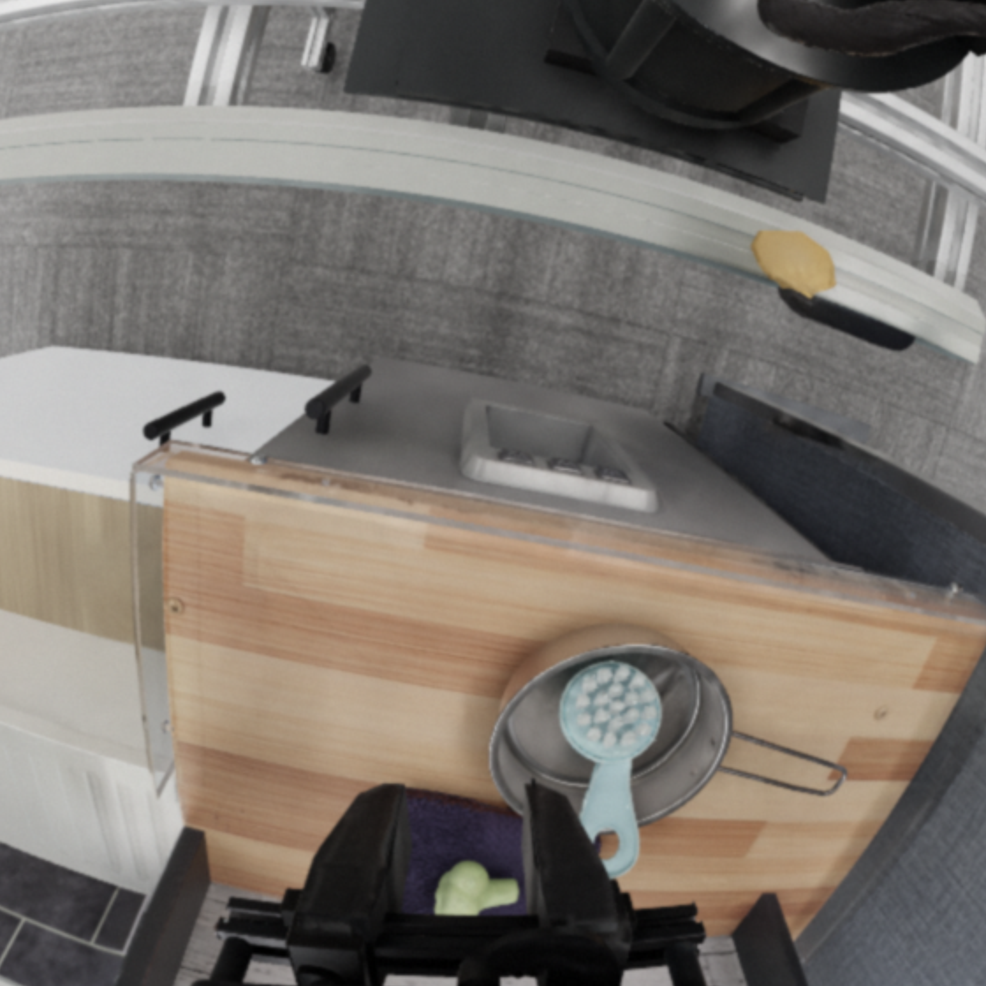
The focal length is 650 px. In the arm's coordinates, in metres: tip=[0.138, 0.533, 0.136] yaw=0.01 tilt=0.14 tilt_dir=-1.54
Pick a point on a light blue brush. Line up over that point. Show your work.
Light blue brush: at (590, 710)
Where the gripper would land: (467, 620)
Error right in the image ≈ 0.049 m
Error up in the image ≈ -0.030 m
Image right, in the arm's axes = (cos(yaw), sin(yaw)) = (cos(0.01), sin(0.01)) = (1.000, 0.010)
Image up, in the arm's axes = (-sin(yaw), cos(yaw)) = (-0.010, 1.000)
Move = error right * image right + error up * image up = 0.049 * (1.000, 0.010) + (-0.030) * (-0.010, 1.000) = (0.049, -0.030) m
Goal = tip + move = (0.138, 0.533) + (0.049, -0.030) = (0.187, 0.503) m
Length of the move = sqrt(0.049^2 + (-0.030)^2) = 0.057 m
Lined up already (within 0.02 m)? 0.057 >= 0.02, so no
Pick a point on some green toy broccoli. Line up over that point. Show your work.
Green toy broccoli: at (465, 897)
Where the gripper would land: (467, 620)
Error right in the image ≈ -0.001 m
Error up in the image ≈ -0.135 m
Image right, in the arm's axes = (cos(yaw), sin(yaw)) = (cos(0.01), sin(0.01)) = (1.000, 0.010)
Image up, in the arm's axes = (-sin(yaw), cos(yaw)) = (-0.010, 1.000)
Move = error right * image right + error up * image up = -0.001 * (1.000, 0.010) + (-0.135) * (-0.010, 1.000) = (0.000, -0.135) m
Goal = tip + move = (0.138, 0.533) + (0.000, -0.135) = (0.138, 0.398) m
Length of the move = sqrt(0.000^2 + (-0.135)^2) = 0.135 m
Lined up already (within 0.02 m)? 0.135 >= 0.02, so no
